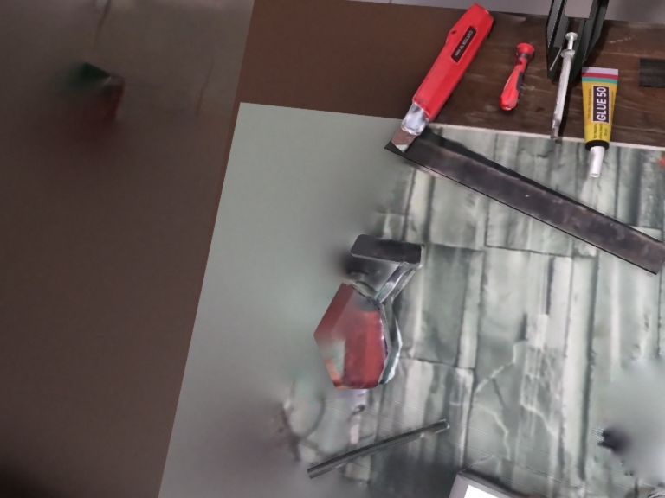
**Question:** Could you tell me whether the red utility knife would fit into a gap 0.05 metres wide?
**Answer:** Yep.

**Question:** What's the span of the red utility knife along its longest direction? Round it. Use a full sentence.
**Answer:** The physical length of the red utility knife comes to roughly 0.16 metres.

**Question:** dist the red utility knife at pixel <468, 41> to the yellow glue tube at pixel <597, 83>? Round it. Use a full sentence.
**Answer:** From the red utility knife at pixel <468, 41> to the yellow glue tube at pixel <597, 83> it is 0.12 metres.

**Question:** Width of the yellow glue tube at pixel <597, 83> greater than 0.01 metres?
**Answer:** Yep.

